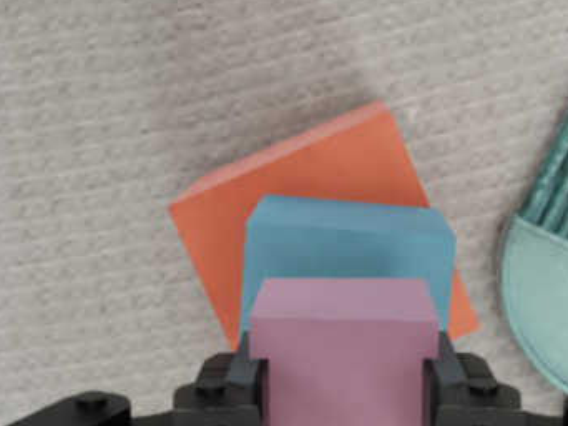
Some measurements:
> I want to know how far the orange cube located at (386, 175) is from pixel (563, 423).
13.9 centimetres.
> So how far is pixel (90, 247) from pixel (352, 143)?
12.4 centimetres.
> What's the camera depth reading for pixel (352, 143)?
29.0 centimetres.
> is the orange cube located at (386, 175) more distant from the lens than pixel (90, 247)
Nope.
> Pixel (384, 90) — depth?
35.6 centimetres.
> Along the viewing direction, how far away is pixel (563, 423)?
16.0 centimetres.
